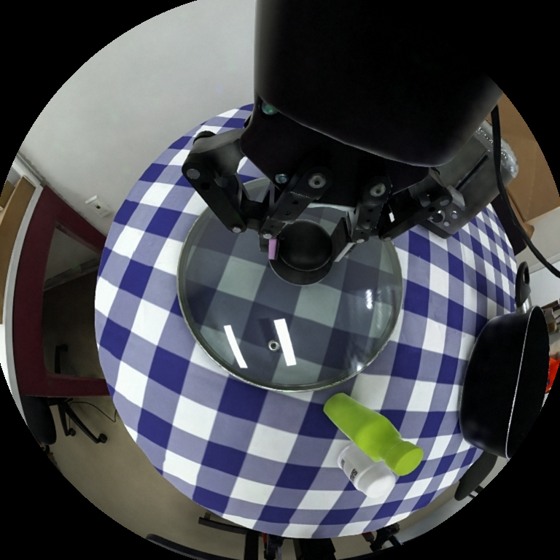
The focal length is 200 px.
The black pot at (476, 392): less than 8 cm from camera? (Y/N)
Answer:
N
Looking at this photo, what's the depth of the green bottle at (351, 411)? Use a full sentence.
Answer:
The camera is separated from the green bottle at (351, 411) by 13.3 cm.
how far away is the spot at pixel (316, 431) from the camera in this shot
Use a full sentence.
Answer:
The distance between the lens and the spot at pixel (316, 431) is 16.9 cm.
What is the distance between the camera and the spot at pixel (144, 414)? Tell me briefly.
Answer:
The spot at pixel (144, 414) sits 15.8 cm from the camera.
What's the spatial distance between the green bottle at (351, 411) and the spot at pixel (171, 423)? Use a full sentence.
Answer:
The 3D distance between the green bottle at (351, 411) and the spot at pixel (171, 423) comes to 18.6 cm.
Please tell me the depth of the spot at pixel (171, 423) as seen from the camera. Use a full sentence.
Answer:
The camera's distance to the spot at pixel (171, 423) comes out to 15.9 cm.
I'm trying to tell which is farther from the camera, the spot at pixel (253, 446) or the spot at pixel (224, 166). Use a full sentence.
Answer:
Of the pair the spot at pixel (253, 446) and the spot at pixel (224, 166), the one farther out is the spot at pixel (253, 446).
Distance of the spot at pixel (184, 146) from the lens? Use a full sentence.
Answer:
Measured from the camera, the spot at pixel (184, 146) is 27.0 cm away.
